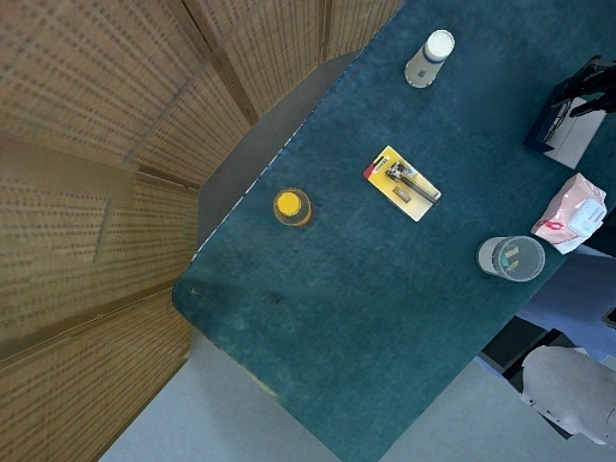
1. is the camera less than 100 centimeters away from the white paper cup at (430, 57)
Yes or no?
yes
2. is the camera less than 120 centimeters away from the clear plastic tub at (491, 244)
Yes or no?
yes
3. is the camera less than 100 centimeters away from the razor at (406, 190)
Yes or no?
yes
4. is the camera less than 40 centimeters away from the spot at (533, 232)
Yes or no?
no
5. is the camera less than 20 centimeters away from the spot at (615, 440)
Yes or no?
no
